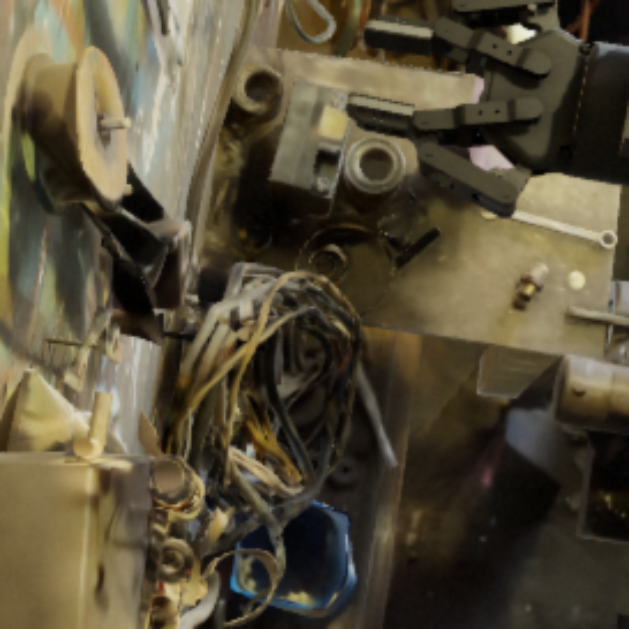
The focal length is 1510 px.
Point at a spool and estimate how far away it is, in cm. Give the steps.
Pixel: (74, 137)
Endpoints: (67, 62), (79, 202)
Apparent size = sqrt((79 - 67)^2 + (202 - 62)^2) = 141 px
Real size: about 6.3 cm
Depth = focal length * real size / apparent size = 1510 * 6.3 / 141 = 67.5 cm
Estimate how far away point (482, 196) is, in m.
0.81
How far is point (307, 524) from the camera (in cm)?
206.8
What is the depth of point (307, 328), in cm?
157.7
